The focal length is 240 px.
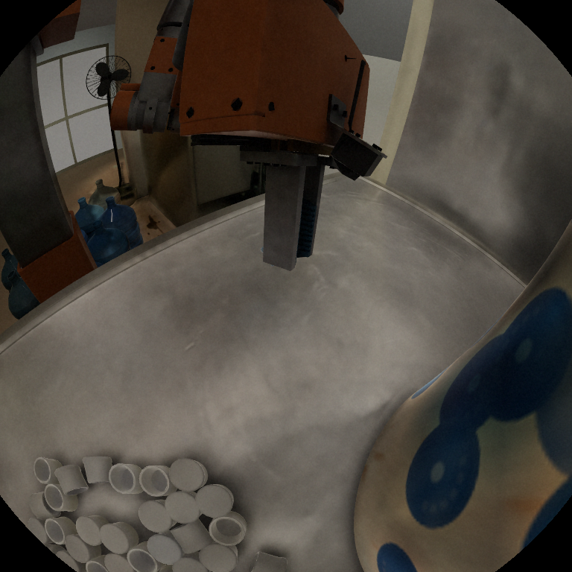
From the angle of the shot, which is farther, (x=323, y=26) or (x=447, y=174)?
(x=447, y=174)

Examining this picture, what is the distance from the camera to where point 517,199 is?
0.864ft

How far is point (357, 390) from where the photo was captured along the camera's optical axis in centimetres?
16.3

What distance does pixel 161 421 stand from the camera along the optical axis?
13.0 centimetres

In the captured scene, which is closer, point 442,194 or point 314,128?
point 314,128

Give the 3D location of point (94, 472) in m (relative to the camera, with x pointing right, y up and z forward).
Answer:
(-0.112, -0.110, 0.081)

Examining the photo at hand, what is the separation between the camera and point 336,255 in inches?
10.44

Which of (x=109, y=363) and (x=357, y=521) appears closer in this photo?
(x=357, y=521)

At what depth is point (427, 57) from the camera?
0.24 m

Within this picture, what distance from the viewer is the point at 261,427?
13.9cm

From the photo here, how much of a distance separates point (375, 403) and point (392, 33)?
1467 millimetres

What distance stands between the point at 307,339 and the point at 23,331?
0.29m

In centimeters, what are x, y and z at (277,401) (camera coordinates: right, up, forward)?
(-0.6, -7.8, 15.3)

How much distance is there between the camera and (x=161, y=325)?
0.18m

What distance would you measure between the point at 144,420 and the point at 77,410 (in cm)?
6.0

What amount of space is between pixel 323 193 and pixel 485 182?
0.30 m

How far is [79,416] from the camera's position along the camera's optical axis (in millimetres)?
115
